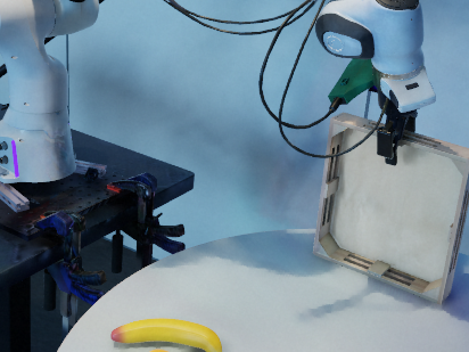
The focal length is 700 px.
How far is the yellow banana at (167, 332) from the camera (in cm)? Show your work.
True size: about 16.0 cm
Edge pixels: (117, 327), (218, 338)
Size in the image = sqrt((218 - 117)^2 + (338 - 327)^2) = 102 px
Distance = focal length * true size / size in the image = 700 * 16.0 / 102 = 109.8 cm
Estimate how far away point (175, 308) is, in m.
1.221
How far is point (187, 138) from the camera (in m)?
2.506
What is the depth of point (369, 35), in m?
1.116
